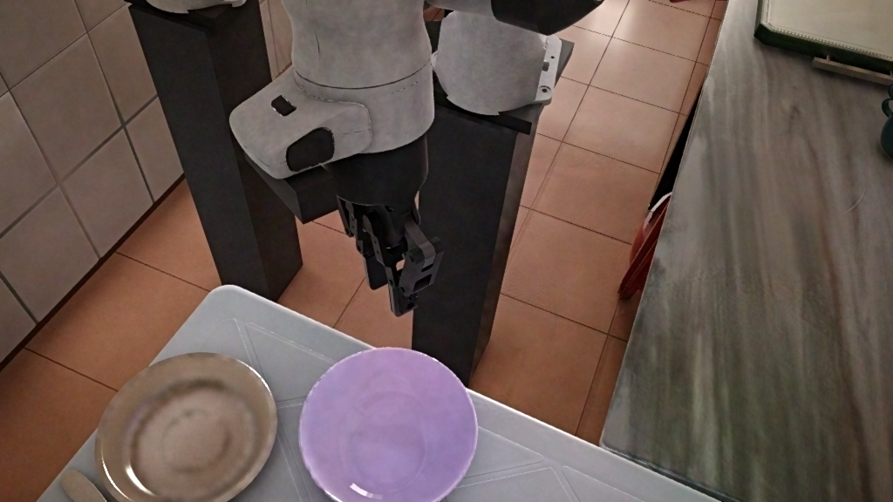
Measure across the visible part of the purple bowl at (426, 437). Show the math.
Actual size: about 15.3 cm
Edge pixels: (299, 424), (477, 424)
Apparent size = 477 - 299 = 178 px
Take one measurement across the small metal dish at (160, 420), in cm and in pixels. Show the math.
Actual size: about 15.3 cm
Edge pixels: (97, 427), (277, 427)
Apparent size = 277 - 97 = 180 px
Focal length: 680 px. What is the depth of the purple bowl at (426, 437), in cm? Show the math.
Distance = focal length * actual size / apparent size = 680 * 15.3 / 178 = 58.4 cm
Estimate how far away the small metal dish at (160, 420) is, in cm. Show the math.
Distance = focal length * actual size / apparent size = 680 * 15.3 / 180 = 57.8 cm
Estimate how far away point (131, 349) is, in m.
1.526
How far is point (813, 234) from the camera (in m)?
0.847
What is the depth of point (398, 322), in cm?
161.3
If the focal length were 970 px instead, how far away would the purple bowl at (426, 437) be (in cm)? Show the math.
Distance = focal length * actual size / apparent size = 970 * 15.3 / 178 = 83.4 cm
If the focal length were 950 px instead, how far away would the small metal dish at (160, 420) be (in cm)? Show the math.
Distance = focal length * actual size / apparent size = 950 * 15.3 / 180 = 80.8 cm
